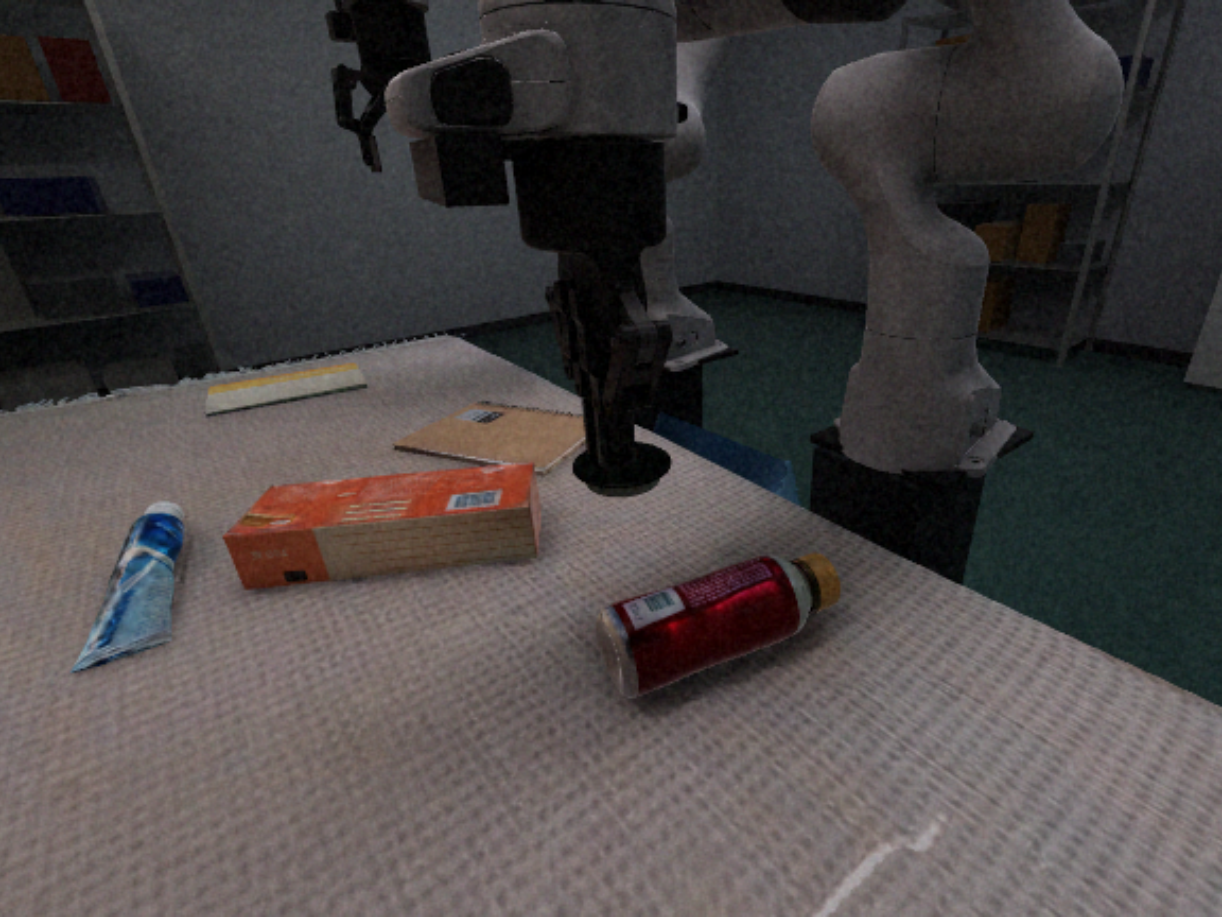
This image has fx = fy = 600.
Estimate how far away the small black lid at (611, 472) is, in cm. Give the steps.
Real span: about 5.9 cm
Endpoints: (577, 479), (672, 462)
Span in pixels = sqrt((672 - 577)^2 + (479 - 462)^2) = 97 px
Distance from the camera = focal length * real span / span in pixels = 600 * 5.9 / 97 = 36.5 cm
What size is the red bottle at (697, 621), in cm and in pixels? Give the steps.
Real span: about 15.0 cm
Endpoints: (602, 659), (814, 576)
Span in pixels = sqrt((814 - 602)^2 + (659 - 576)^2) = 228 px
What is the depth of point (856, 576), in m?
0.482
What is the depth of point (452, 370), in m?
1.018
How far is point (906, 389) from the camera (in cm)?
61.0
